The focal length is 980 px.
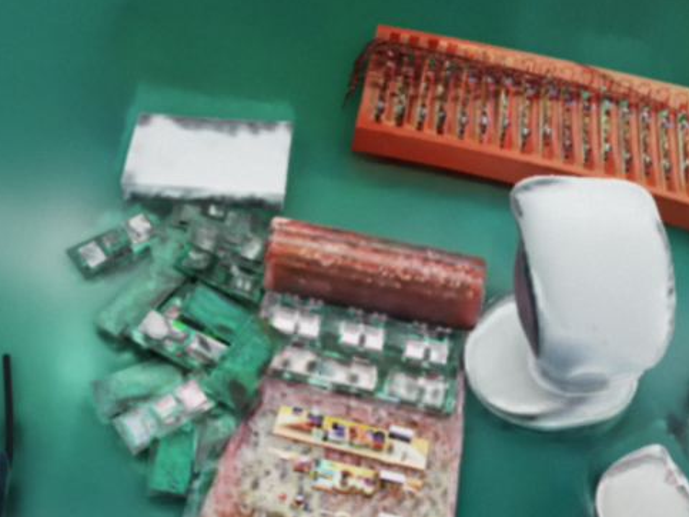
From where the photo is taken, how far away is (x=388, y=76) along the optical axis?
0.864m

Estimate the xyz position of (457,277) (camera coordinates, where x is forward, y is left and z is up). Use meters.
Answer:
(0.697, -0.080, -0.014)

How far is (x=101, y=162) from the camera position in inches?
31.08

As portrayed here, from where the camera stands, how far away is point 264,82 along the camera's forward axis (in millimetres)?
868

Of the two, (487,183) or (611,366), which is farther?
(487,183)

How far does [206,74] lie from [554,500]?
46.6 centimetres

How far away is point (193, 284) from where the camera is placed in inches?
28.20

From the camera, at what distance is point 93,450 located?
63.8 cm

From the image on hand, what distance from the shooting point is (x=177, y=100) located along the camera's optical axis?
842mm

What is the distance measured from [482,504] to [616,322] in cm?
16.3

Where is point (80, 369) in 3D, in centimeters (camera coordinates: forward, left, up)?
(67.3, 18.2, -7.6)

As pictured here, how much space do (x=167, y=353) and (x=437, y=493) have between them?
0.668 ft

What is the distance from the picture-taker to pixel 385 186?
80.9 centimetres

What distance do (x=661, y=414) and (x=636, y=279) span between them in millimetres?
189

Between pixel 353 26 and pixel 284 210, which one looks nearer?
pixel 284 210

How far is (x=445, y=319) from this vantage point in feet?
2.310

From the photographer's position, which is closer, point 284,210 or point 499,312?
point 499,312
